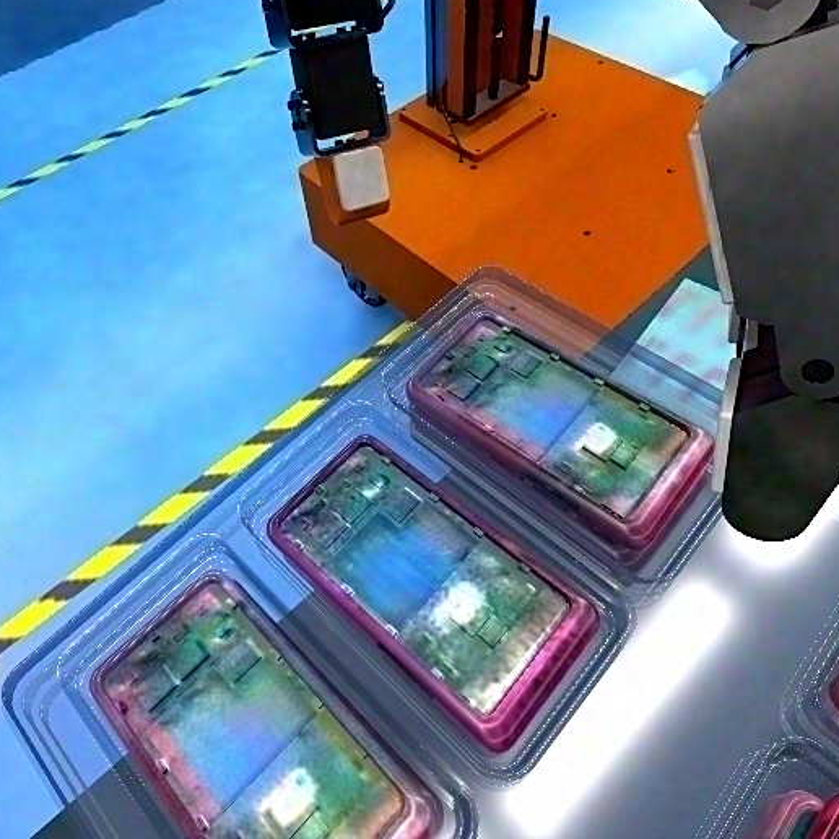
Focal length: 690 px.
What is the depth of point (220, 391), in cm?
127.5
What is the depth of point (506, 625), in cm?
25.4
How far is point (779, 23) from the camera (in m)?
0.103
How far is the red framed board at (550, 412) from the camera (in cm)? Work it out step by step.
True size ≈ 12.3 cm
Endpoints: (445, 342), (682, 500)
Size in pixels = √((682 - 445)² + (500 - 342)²) = 285 px
Depth = focal length · true size / size in pixels = 690 · 12.3 / 285 = 29.8 cm
